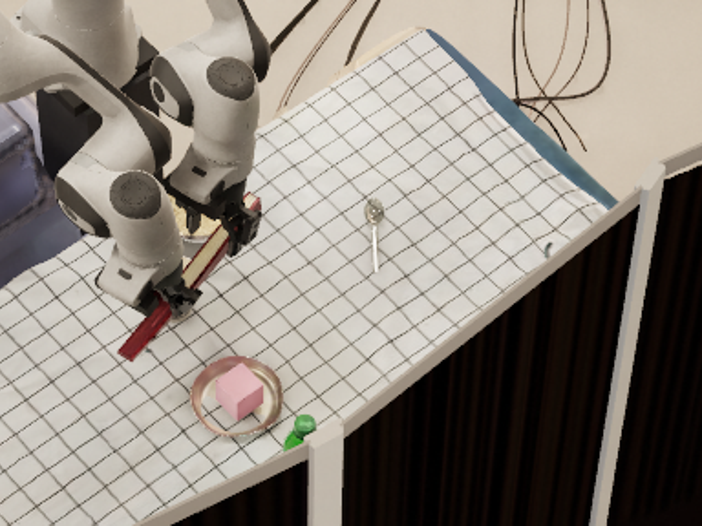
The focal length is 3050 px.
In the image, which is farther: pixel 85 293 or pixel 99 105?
pixel 85 293

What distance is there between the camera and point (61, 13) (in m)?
4.622

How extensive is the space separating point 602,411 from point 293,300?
86.8cm

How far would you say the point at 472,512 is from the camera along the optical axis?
368.4cm

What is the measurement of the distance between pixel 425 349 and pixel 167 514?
1.373 m

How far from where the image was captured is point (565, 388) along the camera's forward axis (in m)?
3.638

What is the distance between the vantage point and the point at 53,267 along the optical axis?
14.979 ft

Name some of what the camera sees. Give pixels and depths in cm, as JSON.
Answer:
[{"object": "pink cube", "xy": [240, 389], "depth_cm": 439.3}, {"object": "round metal dish", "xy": [271, 417], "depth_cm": 442.4}, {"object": "spoon", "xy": [373, 210], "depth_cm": 463.9}]

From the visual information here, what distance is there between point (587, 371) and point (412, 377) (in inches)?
17.34

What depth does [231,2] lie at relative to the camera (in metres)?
4.257

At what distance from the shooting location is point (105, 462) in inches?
172.36

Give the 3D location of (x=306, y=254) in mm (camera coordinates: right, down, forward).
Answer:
(-67, -12, 4592)

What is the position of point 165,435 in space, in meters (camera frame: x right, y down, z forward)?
(-0.268, 0.250, 4.405)

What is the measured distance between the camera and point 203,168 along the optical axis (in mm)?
4247

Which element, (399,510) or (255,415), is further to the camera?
(255,415)

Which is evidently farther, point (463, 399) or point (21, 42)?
point (21, 42)

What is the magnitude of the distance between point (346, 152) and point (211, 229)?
261mm

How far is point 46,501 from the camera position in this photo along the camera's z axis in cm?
434.4
